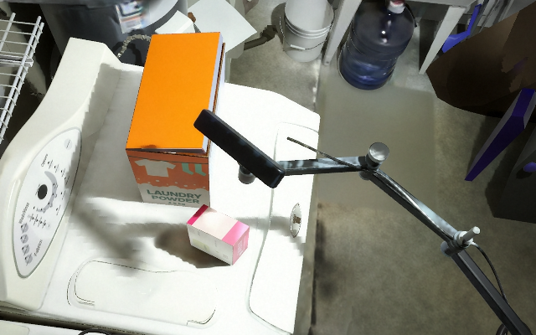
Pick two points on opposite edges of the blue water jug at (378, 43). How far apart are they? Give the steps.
Physical size ≈ 26.5 cm
Edge pixels: (349, 32), (403, 52)
Size in the image = sqrt((403 - 349)^2 + (52 - 32)^2) = 58 px
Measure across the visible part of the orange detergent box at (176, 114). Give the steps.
Physical size ≈ 38.9 cm
Edge pixels: (164, 204), (188, 32)
Size in the image = sqrt((188 - 164)^2 + (204 - 32)^2) = 174 px
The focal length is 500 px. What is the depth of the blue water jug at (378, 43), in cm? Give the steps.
Distance = focal length * physical size / size in the image = 500 * 26.5 / 58 = 228.4 cm
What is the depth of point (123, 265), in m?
1.111
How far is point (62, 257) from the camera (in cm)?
110.7
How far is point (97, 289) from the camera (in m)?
1.084
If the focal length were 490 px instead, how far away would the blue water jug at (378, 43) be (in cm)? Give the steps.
Distance = focal length * physical size / size in the image = 490 * 26.5 / 58 = 223.9 cm
